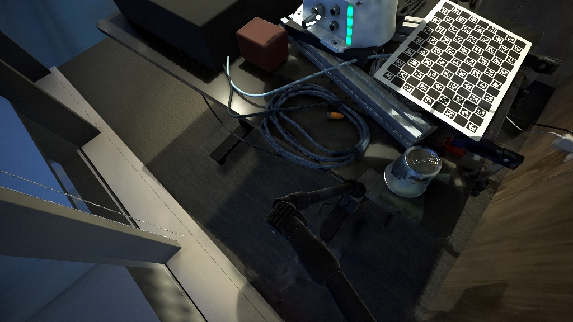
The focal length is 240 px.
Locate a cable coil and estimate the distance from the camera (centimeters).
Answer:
[318, 91], 49.2 centimeters

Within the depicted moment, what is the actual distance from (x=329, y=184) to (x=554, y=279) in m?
0.830

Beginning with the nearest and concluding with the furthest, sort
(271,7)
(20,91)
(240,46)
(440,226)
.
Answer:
(440,226) → (240,46) → (271,7) → (20,91)

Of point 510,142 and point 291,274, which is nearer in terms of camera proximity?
point 291,274

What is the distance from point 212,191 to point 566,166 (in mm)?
1459

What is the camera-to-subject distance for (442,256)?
1057mm

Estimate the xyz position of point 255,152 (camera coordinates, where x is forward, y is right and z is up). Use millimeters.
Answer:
(1400, -184, 51)

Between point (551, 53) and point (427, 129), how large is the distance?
1.626m

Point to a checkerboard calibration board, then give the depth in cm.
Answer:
[478, 58], 45.1 cm

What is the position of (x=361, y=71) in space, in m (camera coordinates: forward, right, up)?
(0.476, 0.151, 0.180)

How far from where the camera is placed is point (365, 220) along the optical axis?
1.160 meters

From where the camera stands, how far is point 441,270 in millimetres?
1033

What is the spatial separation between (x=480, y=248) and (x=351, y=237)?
0.497 metres

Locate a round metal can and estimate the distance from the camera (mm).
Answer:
(411, 173), 350 mm

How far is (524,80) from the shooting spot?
0.504 meters

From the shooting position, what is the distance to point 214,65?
55.9cm

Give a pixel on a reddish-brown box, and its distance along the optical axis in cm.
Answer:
(262, 34), 50.9 cm

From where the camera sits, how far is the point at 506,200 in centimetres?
101.6

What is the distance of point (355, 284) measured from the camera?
1040 mm

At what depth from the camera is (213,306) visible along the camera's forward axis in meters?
1.035

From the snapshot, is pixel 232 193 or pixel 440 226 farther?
pixel 232 193
